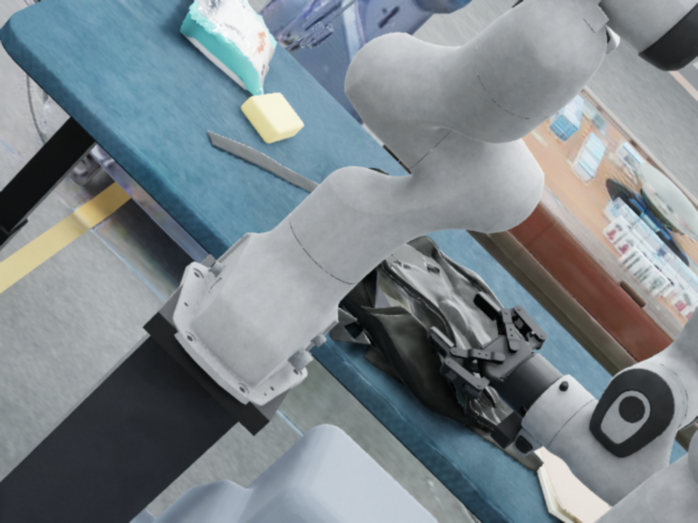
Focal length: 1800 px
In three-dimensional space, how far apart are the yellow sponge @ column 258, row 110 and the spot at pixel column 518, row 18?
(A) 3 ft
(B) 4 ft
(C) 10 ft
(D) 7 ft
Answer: A
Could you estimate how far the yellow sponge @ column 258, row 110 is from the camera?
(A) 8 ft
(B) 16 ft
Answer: A
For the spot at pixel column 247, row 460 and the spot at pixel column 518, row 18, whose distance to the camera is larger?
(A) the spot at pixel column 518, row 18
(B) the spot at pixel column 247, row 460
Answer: B
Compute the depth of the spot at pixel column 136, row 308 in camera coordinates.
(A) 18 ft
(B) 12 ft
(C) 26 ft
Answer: B
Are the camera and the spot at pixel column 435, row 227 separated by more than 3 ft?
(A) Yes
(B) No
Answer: A
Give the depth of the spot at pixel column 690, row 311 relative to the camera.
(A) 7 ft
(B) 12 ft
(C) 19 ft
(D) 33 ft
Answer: B
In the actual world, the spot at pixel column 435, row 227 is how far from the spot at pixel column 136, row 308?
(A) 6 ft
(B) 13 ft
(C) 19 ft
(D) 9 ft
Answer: A
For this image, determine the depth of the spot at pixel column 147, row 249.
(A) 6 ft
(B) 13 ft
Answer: B
